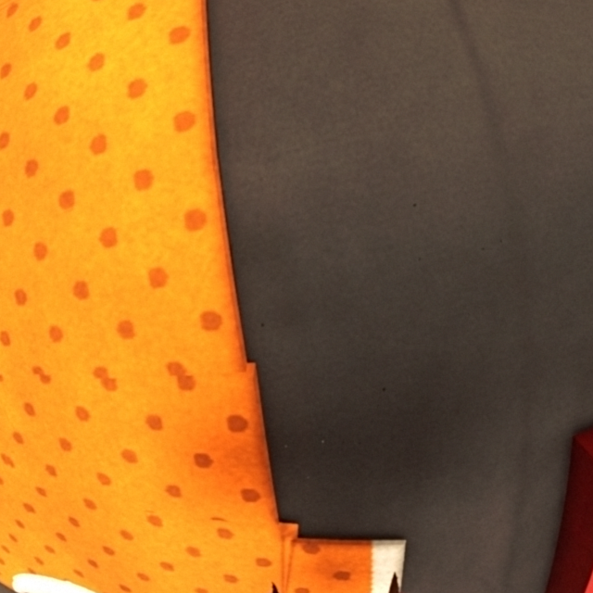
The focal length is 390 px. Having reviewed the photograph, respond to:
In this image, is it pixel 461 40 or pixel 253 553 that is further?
pixel 253 553

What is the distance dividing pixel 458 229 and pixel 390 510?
4.76 inches

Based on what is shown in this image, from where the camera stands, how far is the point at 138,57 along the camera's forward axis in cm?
12.1

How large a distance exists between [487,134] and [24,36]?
0.658 feet

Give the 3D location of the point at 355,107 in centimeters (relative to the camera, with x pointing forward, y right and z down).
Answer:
(12.3, 2.0, -6.5)

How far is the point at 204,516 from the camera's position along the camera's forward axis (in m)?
0.156

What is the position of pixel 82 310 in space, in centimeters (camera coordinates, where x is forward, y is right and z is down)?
(14.2, -8.6, 0.5)

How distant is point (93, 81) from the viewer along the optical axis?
124 mm

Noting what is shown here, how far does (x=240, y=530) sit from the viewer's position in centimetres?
15.5

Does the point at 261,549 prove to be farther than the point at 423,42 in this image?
Yes

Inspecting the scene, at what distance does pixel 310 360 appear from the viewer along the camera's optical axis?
0.141 meters

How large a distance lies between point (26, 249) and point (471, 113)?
7.18 inches

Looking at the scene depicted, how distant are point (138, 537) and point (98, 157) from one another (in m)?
0.181

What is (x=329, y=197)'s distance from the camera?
130mm

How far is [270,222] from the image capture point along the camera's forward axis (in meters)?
0.133

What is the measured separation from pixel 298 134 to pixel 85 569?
0.266m

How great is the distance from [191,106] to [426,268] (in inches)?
3.92

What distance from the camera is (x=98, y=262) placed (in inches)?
5.41

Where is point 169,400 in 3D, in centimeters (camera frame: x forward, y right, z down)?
(14.5, -5.0, 4.1)

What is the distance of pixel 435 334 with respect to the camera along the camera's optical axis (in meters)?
0.135
